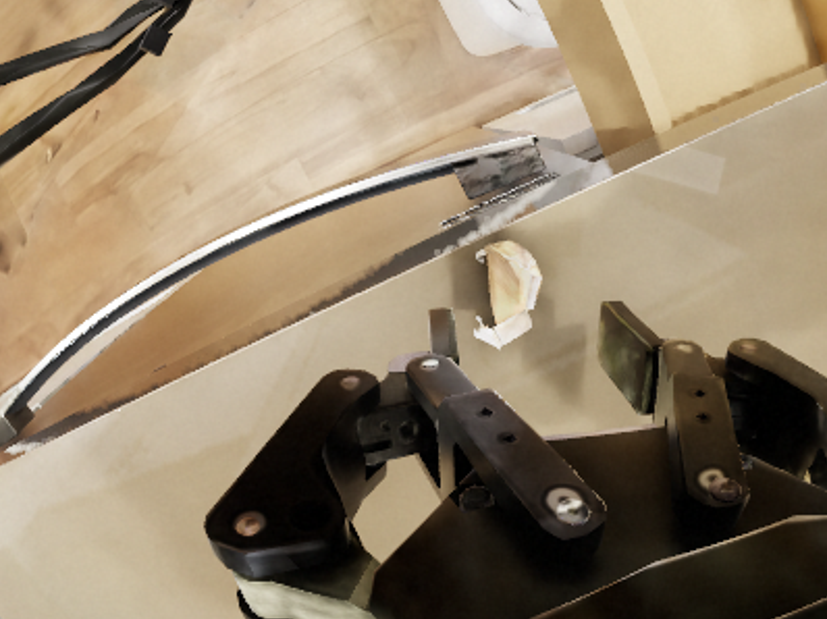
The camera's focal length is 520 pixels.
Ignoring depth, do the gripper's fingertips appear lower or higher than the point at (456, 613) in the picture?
higher
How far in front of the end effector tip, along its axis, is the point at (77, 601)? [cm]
4 cm
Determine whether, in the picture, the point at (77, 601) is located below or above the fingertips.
below
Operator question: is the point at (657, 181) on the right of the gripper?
yes
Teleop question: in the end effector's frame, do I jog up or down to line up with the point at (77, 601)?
down
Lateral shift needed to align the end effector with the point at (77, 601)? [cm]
left: 32 cm
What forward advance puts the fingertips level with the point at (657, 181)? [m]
0.04 m
